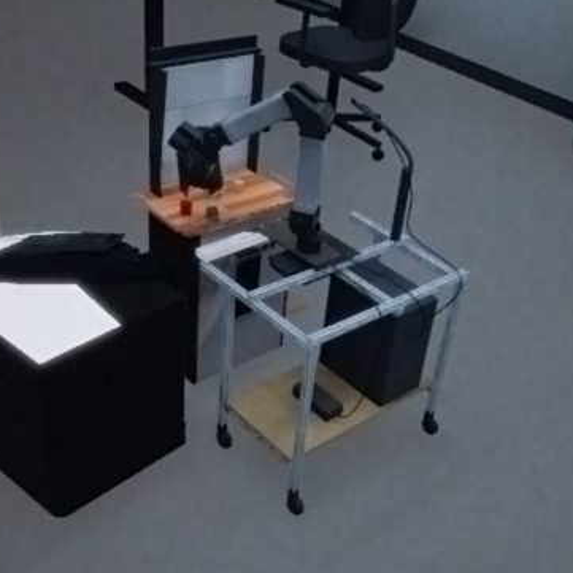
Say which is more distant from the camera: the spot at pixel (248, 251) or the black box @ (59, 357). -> the spot at pixel (248, 251)
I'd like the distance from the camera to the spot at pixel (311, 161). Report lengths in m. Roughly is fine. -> 2.0 m
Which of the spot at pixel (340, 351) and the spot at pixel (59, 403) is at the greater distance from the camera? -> the spot at pixel (340, 351)
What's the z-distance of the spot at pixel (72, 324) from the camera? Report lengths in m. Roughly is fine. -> 1.9 m
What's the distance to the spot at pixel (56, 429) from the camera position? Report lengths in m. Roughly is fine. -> 1.9 m
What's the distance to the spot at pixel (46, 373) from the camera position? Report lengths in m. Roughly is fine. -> 1.8 m
